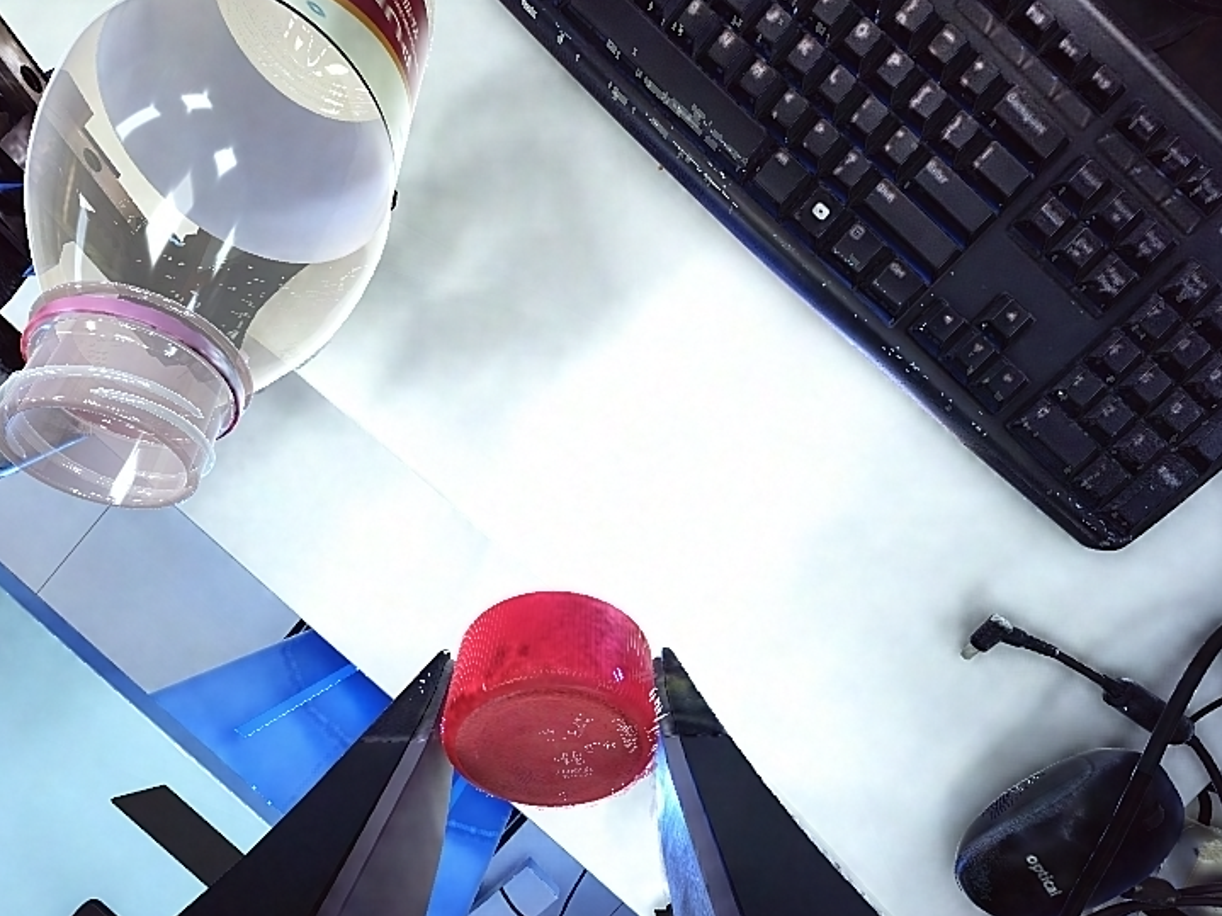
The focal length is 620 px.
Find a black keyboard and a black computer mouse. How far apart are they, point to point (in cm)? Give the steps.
Black keyboard: pixel (1057, 294), depth ≈ 27.2 cm
Black computer mouse: pixel (1029, 853), depth ≈ 28.4 cm
Offset in the image plane ≈ 25.3 cm
Depth offset = 28.4 - 27.2 = 1.2 cm
Distance = √(offset in the image plane² + depth offset²) = √(25.3² + 1.2²) = 25.3 cm
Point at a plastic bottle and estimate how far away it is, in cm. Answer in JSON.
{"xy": [208, 289], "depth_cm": 10.3}
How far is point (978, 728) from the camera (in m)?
0.31
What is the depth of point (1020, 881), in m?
0.28
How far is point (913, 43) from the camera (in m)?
0.26
